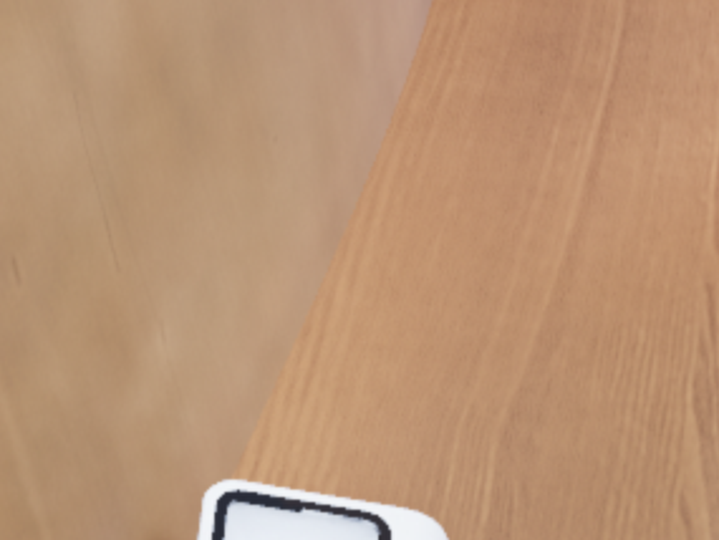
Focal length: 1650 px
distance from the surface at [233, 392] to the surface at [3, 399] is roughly 24.3 centimetres
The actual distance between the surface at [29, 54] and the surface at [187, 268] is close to 18.3 centimetres.
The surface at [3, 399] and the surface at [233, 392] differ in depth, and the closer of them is the surface at [3, 399].
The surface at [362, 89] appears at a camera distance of 112.1 centimetres.
